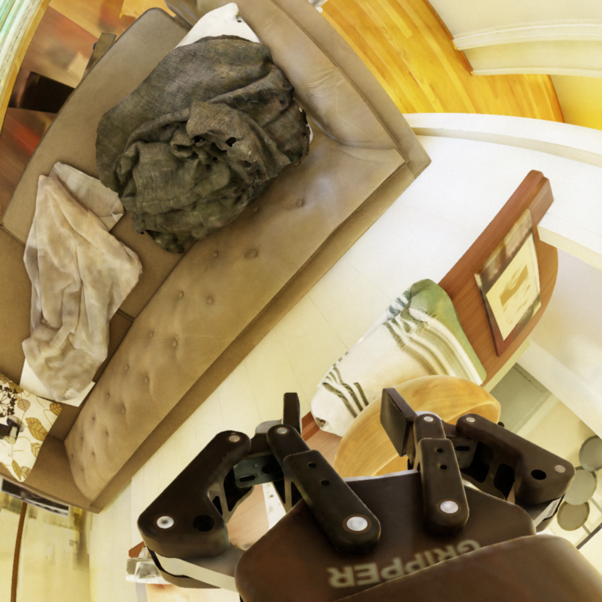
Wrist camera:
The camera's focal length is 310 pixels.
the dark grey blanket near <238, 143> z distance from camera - 48 centimeters
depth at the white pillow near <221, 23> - 39 centimeters
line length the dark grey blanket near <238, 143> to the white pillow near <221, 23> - 26 centimeters
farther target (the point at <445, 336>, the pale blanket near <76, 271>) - the pale blanket near <76, 271>
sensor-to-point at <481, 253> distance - 40 centimeters
